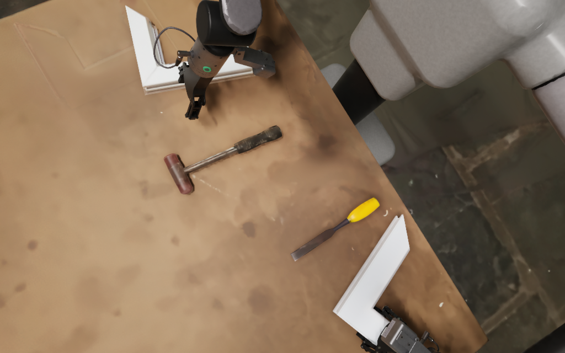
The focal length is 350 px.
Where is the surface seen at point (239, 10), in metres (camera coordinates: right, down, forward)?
(-0.057, -0.220, 0.459)

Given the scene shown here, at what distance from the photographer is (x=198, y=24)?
506mm

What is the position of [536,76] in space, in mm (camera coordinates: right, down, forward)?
(336, -132, 458)

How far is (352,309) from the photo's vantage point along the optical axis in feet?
2.473

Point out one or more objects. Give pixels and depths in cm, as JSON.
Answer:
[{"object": "mallet", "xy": [181, 184], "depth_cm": 74.6}, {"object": "yellow handled chisel", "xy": [371, 203], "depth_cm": 81.5}]

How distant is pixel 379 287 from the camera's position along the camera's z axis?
2.533 feet

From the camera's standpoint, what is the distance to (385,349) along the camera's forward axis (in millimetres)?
692

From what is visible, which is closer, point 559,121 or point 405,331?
point 559,121

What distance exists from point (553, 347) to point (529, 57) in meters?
0.414

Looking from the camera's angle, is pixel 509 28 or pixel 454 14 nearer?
pixel 509 28

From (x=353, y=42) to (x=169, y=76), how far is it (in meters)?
0.409

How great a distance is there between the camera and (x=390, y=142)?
57.23 inches

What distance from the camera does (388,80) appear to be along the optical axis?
69.3 centimetres

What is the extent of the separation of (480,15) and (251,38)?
30.6 cm

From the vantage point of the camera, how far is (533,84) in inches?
18.47

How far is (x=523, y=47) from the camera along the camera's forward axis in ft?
1.485

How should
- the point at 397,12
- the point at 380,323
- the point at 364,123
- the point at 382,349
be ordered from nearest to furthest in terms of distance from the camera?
the point at 397,12, the point at 382,349, the point at 380,323, the point at 364,123

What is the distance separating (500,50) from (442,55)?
8.0 cm
